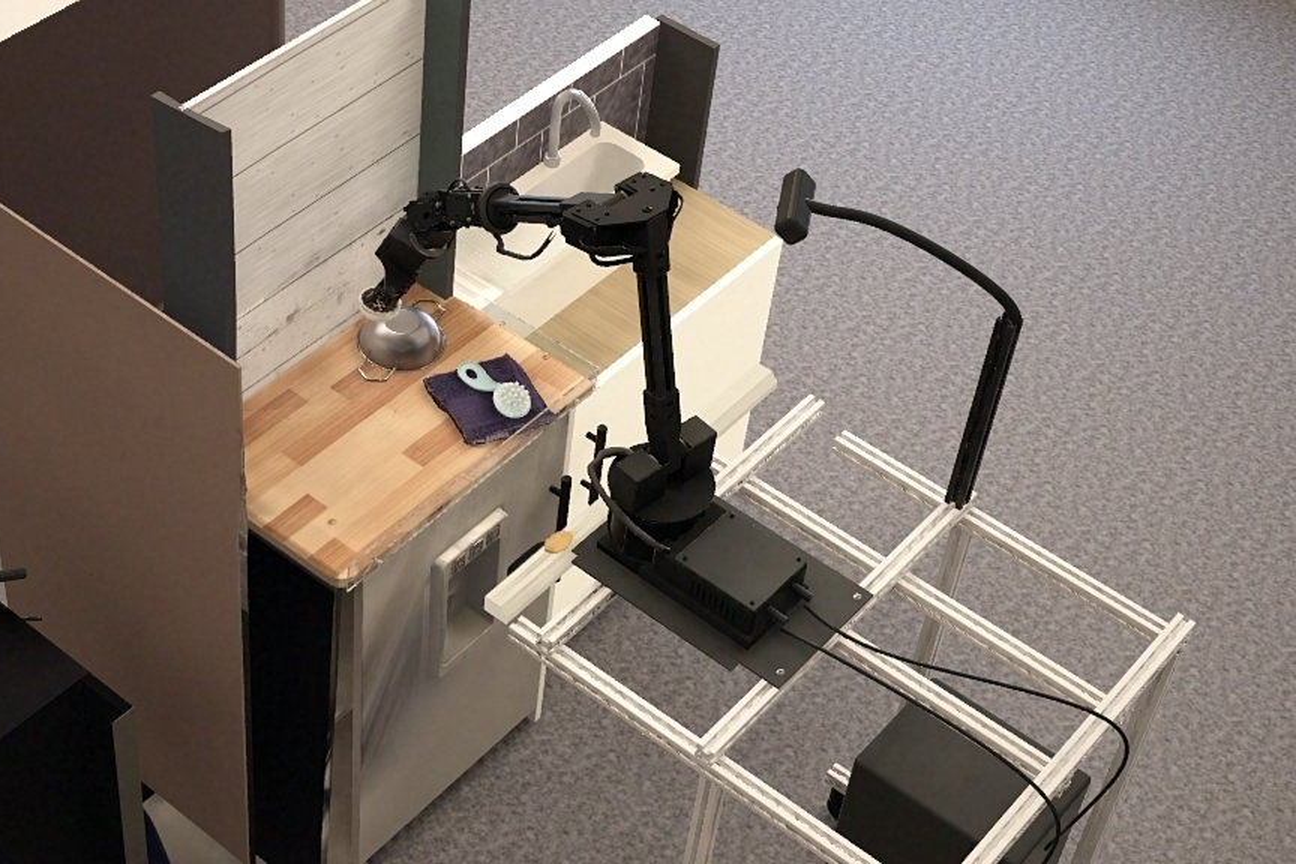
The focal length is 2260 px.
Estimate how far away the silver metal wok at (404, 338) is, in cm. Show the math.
Physical size ≈ 9.1 cm
Edge pixels: (361, 353), (440, 327)
Size in the image = √((440 - 361)² + (353 - 327)²) = 83 px
Distance from the camera = focal length × physical size / size in the image = 2260 × 9.1 / 83 = 247.8 cm
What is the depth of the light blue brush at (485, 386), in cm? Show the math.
Physical size ≈ 8.9 cm
Edge pixels: (457, 372), (529, 408)
Size in the image = √((529 - 457)² + (408 - 372)²) = 80 px
Distance from the camera = focal length × physical size / size in the image = 2260 × 8.9 / 80 = 251.4 cm
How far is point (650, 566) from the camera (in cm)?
221.7
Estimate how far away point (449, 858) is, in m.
2.71
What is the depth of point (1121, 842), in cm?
279.2
